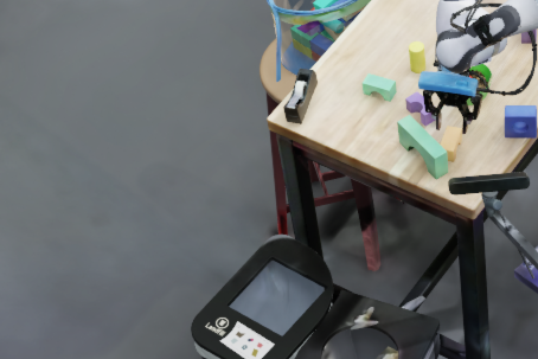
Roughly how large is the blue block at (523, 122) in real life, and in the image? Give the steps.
Physical size ≈ 7.6 cm
Edges: (504, 122), (536, 122)
Size in the image = 536 - 504 = 32 px
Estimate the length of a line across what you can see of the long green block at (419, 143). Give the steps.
Physical size ≈ 16.9 cm
Edges: (398, 122), (447, 171)
Size in the image = √((447 - 398)² + (171 - 122)²) = 69 px
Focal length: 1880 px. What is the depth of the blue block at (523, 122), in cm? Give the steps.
Depth = focal length × physical size / size in the image = 1880 × 7.6 / 32 = 446.5 cm
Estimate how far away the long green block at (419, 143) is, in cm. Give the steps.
Depth = focal length × physical size / size in the image = 1880 × 16.9 / 69 = 460.5 cm
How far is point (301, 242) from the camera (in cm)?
499.5
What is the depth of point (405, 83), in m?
4.673
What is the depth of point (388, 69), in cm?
470.8
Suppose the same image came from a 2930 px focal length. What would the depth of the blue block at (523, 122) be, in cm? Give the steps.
Depth = focal length × physical size / size in the image = 2930 × 7.6 / 32 = 695.9 cm
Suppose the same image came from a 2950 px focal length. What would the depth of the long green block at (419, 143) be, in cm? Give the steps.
Depth = focal length × physical size / size in the image = 2950 × 16.9 / 69 = 722.5 cm
